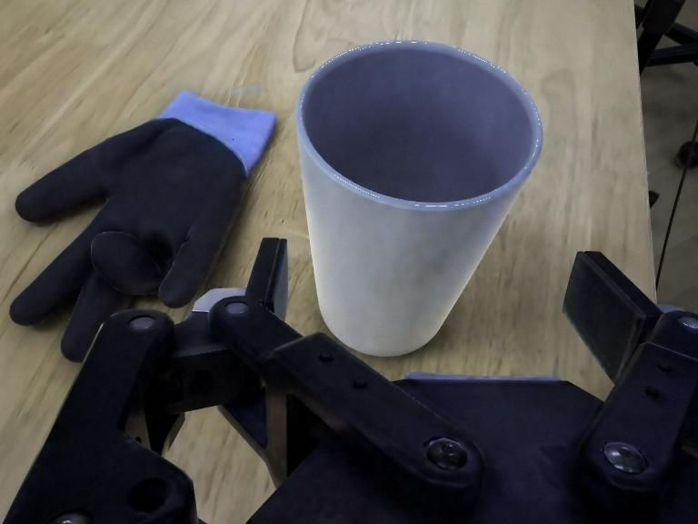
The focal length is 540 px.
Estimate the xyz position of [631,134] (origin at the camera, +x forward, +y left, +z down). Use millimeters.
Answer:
(373, -196, -89)

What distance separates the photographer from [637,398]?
0.087 meters

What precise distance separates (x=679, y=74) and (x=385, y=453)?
183.5 centimetres

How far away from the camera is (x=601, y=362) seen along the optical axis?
0.466 feet

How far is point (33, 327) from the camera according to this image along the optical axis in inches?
10.61

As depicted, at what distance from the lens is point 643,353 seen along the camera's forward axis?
3.90 inches

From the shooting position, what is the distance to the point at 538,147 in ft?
0.579

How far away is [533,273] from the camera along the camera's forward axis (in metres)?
0.303

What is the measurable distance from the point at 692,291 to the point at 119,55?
3.826ft

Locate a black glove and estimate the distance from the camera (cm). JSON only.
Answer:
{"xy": [180, 236], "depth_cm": 29.0}

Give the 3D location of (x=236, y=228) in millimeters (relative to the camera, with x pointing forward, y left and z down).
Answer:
(311, 65, -19)

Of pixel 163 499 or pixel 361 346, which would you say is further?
pixel 361 346

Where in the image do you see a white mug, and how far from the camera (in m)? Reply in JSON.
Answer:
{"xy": [427, 127], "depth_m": 0.234}

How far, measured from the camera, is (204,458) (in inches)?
9.39

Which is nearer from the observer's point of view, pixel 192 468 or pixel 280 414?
pixel 280 414

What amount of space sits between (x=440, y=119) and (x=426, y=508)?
184 millimetres

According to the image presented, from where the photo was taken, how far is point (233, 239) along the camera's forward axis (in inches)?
12.05

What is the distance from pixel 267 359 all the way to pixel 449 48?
0.156 m

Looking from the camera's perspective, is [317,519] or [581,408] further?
[581,408]
